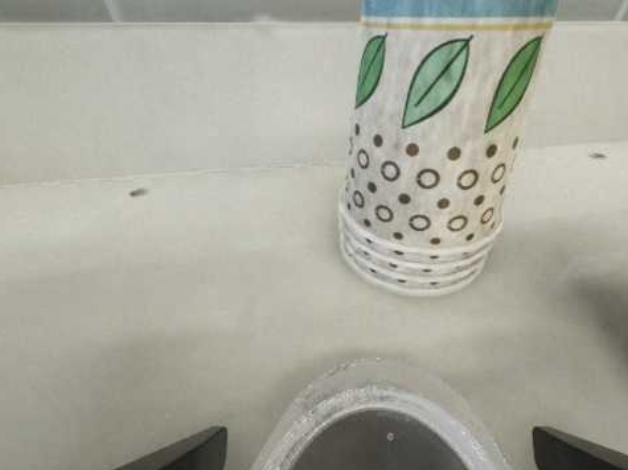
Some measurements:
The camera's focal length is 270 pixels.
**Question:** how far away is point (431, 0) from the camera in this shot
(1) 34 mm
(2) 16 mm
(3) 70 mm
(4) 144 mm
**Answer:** 3

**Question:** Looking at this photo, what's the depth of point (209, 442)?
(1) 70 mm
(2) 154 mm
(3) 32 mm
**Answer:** 1

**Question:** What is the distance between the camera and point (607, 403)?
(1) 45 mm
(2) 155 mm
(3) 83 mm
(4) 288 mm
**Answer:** 3

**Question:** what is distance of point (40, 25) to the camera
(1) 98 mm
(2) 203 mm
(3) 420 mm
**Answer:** 2

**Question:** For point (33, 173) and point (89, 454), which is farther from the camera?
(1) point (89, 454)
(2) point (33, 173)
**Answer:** 2

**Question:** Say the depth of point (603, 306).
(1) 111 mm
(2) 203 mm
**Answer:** 1

